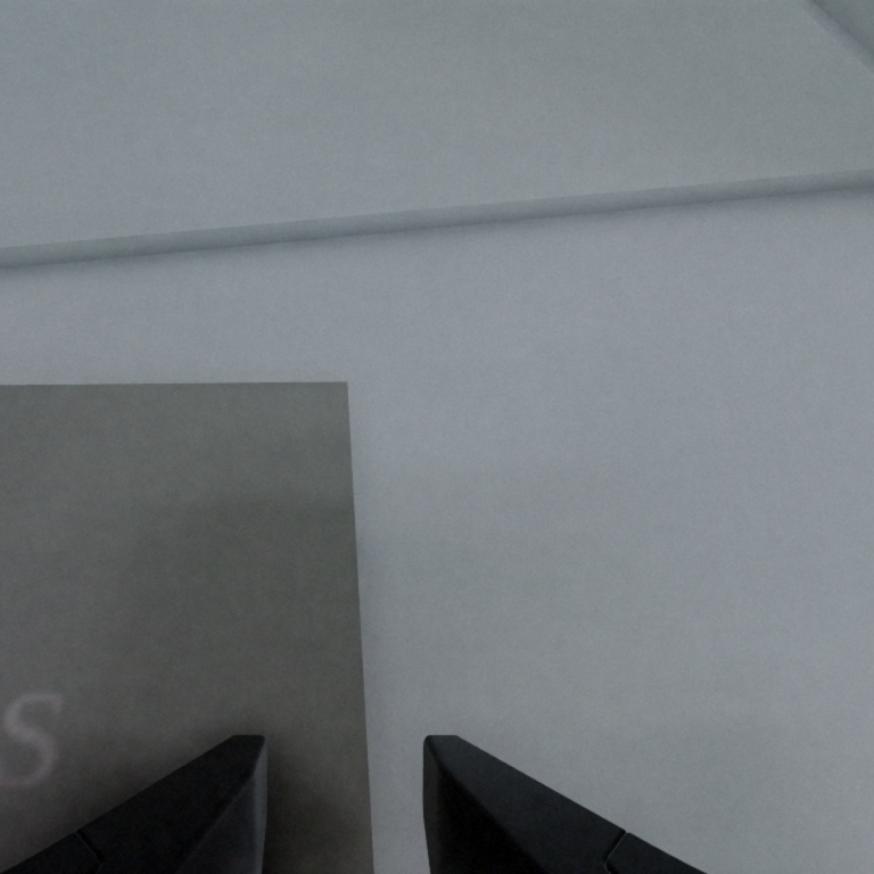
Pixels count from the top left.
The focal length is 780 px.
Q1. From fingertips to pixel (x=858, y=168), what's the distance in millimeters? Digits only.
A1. 263

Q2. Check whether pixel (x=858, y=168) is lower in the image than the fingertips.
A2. no

